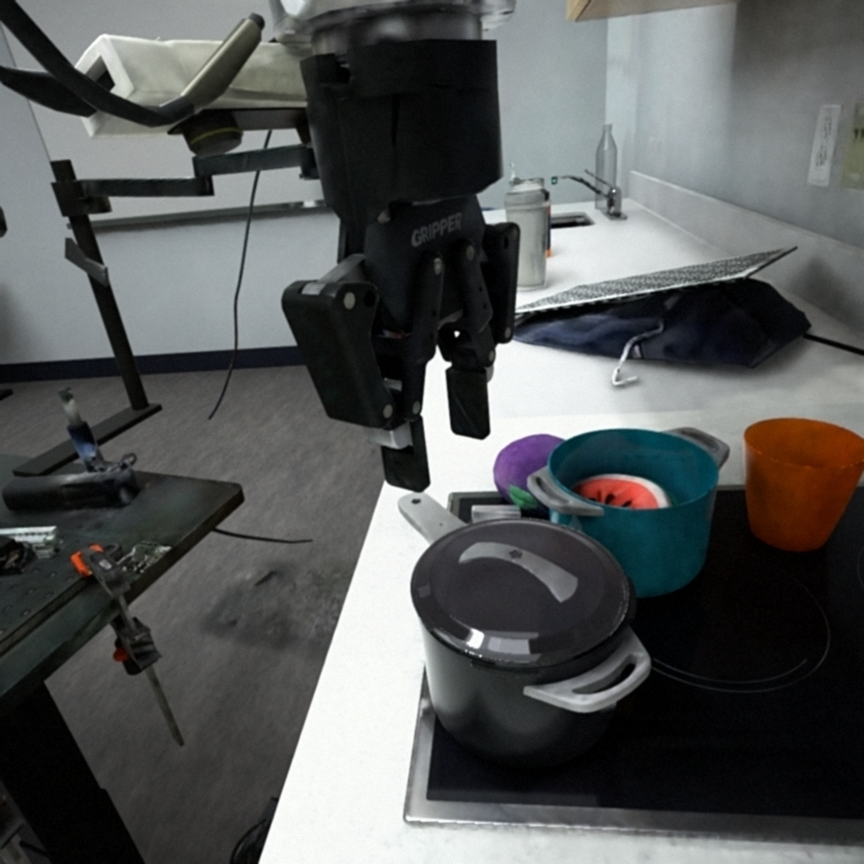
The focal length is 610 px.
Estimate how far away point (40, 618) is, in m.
0.59
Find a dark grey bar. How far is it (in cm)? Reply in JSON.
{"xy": [35, 497], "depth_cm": 77.8}
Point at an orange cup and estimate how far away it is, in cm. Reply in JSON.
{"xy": [781, 483], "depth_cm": 41.7}
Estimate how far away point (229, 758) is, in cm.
133.2
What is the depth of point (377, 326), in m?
0.26
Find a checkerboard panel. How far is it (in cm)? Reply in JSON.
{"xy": [720, 274], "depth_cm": 79.3}
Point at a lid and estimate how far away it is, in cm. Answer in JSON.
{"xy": [506, 610], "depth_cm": 29.3}
